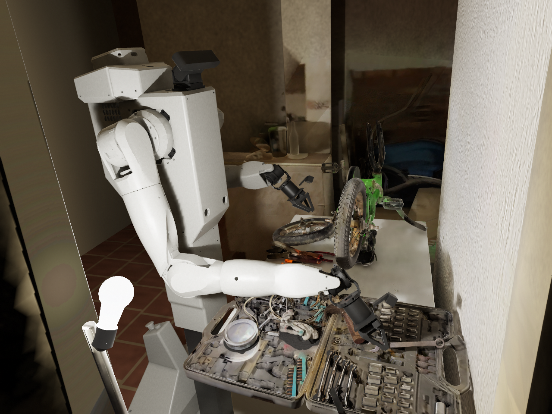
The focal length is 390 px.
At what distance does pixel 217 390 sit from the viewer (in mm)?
1622

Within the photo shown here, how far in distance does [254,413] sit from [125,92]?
112.8 centimetres

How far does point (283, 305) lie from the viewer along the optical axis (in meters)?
1.288

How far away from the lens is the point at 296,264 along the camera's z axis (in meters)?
1.045

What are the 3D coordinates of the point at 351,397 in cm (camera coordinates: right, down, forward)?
(18.3, 46.1, 94.0)

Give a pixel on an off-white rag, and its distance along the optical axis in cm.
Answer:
[304, 330], 110.6 cm

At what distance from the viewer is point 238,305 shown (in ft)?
4.301

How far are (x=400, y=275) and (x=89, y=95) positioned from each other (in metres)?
1.243

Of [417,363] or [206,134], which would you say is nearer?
[417,363]

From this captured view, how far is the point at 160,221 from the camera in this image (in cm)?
109.8

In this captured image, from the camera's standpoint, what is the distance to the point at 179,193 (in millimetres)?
1263

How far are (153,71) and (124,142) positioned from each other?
0.309 meters

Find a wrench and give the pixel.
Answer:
(406, 343)

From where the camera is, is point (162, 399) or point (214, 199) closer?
point (214, 199)

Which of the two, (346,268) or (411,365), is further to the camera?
(346,268)

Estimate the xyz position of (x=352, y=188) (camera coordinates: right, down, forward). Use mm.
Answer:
(244, -59, 1233)

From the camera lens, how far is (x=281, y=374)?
103.3 cm

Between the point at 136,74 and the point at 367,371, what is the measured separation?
3.491ft

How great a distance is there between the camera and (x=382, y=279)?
1.460 meters

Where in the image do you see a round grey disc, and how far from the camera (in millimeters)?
[241, 335], 1146 millimeters
